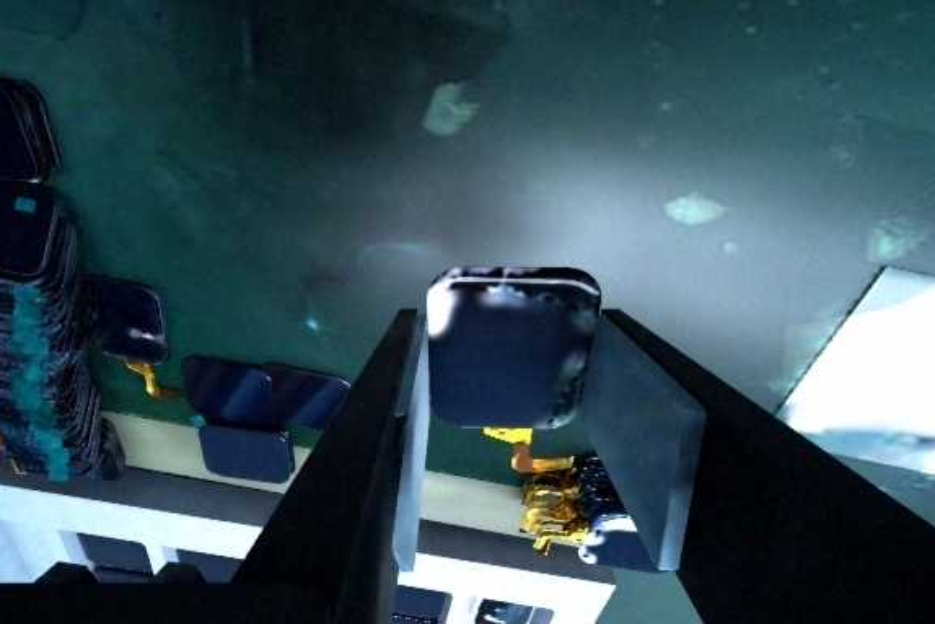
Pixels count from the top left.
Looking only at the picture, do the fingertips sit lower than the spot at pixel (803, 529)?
no
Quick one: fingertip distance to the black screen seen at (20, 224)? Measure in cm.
19.8 cm
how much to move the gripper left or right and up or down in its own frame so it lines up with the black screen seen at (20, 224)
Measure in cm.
left 18.5 cm, then up 2.7 cm
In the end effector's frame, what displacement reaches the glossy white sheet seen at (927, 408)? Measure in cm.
right 19.8 cm, then down 5.5 cm, then forward 6.7 cm
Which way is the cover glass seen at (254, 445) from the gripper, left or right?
left
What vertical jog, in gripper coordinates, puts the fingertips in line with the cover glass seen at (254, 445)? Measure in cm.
down 8.9 cm
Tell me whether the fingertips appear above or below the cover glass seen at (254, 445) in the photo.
above
